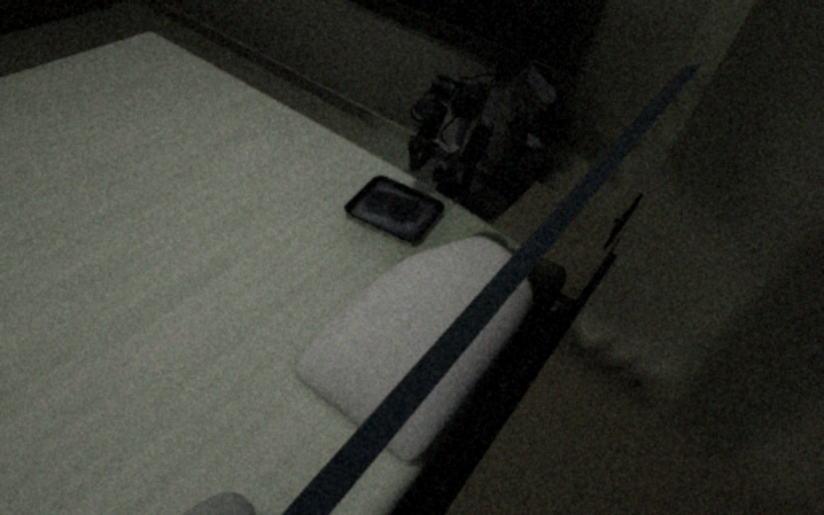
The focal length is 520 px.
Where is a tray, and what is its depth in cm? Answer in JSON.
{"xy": [375, 208], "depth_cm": 157.6}
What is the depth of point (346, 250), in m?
1.45
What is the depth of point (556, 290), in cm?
146.6
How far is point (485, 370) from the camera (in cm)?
117.1
